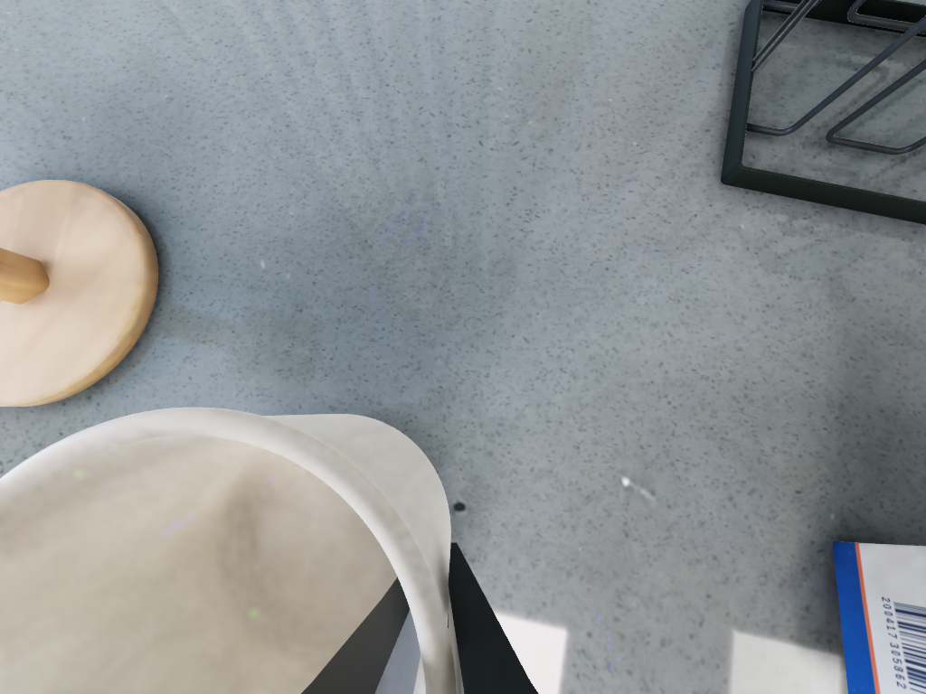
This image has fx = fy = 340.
Question: Can you see if the black metal cup rack at pixel 861,201 is left of the fingertips?
Answer: No

Question: Which way in the onboard image, up or down, gets the tool pointing at the black metal cup rack at pixel 861,201? Use a full sentence.
Answer: Per the wrist feed, pointing the jaws at the black metal cup rack at pixel 861,201 needs a move up.

Question: How far ahead of the fingertips is the black metal cup rack at pixel 861,201, measured along the gripper's pointing direction? Use a full sentence.
Answer: Ignoring sideways offset, the black metal cup rack at pixel 861,201 is ahead of the fingertips along the gripper's axis by 11.7 cm.

